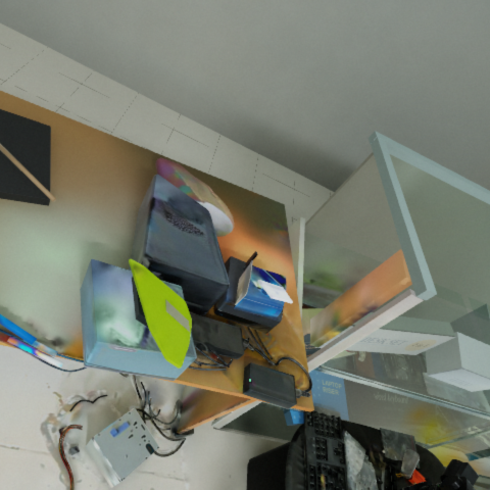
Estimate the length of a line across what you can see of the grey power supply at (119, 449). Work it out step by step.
True size: about 19.6 cm
Edge pixels: (97, 466), (148, 429)
Apparent size = sqrt((148 - 97)^2 + (466 - 429)^2) = 63 px
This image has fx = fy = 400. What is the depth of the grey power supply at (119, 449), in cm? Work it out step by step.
Distance = focal length * true size / apparent size = 400 * 19.6 / 63 = 124.4 cm
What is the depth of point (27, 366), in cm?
136.0
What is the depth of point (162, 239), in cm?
77.0
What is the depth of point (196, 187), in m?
0.999
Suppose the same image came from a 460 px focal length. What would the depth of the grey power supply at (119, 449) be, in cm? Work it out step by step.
Distance = focal length * true size / apparent size = 460 * 19.6 / 63 = 143.1 cm
